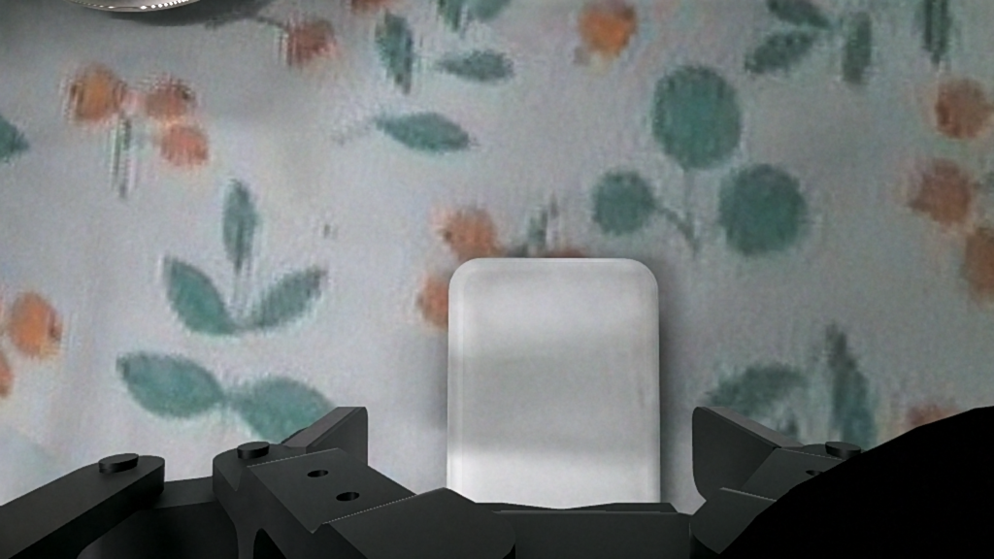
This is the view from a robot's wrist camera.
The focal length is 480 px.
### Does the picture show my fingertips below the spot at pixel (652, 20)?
Yes.

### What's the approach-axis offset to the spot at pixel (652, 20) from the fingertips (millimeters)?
Around 31 mm.

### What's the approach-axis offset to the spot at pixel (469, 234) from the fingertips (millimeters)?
Around 32 mm.

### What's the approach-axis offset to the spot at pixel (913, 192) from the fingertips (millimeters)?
Around 28 mm.

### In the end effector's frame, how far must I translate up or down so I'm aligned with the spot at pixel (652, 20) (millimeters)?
Up 135 mm.

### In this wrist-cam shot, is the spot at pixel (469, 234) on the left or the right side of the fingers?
Left.

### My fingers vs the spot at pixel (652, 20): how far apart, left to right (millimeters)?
Right 46 mm.

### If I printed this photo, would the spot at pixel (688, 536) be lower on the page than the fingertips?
Yes.

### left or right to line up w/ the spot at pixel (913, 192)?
Right.

